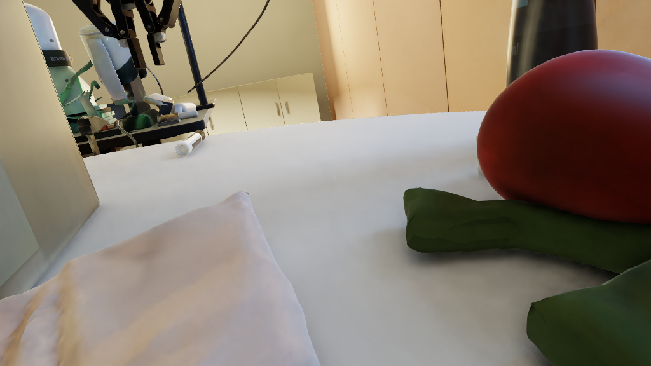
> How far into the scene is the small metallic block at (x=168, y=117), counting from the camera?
811 millimetres.
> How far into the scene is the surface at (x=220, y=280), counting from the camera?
101 millimetres.
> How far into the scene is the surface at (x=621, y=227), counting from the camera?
122 millimetres.
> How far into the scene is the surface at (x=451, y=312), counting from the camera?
127 millimetres.
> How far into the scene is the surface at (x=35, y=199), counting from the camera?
230 millimetres.
